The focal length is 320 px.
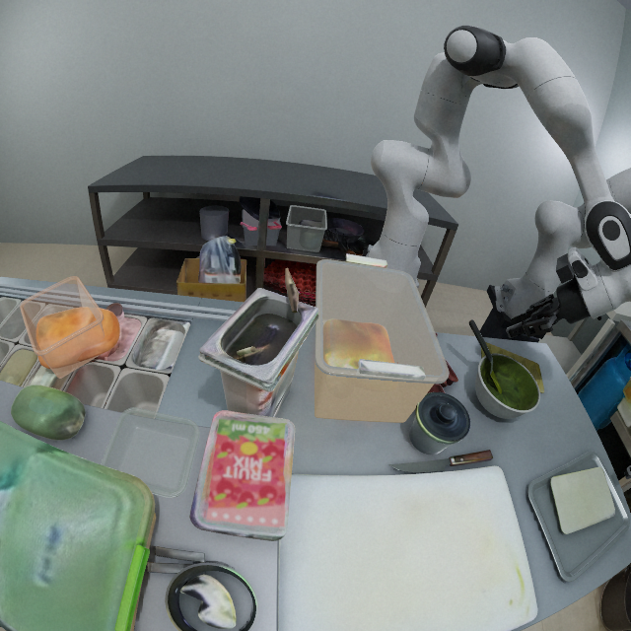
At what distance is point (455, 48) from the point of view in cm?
38.2

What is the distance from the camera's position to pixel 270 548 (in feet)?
1.073

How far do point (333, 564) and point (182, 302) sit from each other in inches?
24.96

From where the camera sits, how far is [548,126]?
0.372m

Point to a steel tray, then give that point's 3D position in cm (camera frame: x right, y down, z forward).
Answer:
[575, 562], at (47.9, 45.6, 31.8)

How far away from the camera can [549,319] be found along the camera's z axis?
17.89 inches

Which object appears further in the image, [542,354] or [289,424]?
[542,354]

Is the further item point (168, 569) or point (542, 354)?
point (542, 354)

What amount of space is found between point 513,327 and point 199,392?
0.603 metres

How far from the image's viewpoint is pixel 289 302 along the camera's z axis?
0.483 m

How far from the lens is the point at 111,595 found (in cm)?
18.4

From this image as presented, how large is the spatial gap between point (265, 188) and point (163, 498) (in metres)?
1.382

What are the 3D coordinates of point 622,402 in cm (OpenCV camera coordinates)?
(153.9, 43.7, 102.8)

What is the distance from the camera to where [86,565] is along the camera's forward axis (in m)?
0.199

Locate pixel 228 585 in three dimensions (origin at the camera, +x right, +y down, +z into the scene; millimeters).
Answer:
(-102, 314, 269)

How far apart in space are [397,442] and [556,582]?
42.7cm

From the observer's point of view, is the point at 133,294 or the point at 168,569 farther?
the point at 133,294

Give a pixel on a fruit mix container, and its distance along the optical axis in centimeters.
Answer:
(246, 506), 33.1 centimeters

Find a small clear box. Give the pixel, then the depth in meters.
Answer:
(159, 463), 0.386 meters

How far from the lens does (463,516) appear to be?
40.5 centimetres
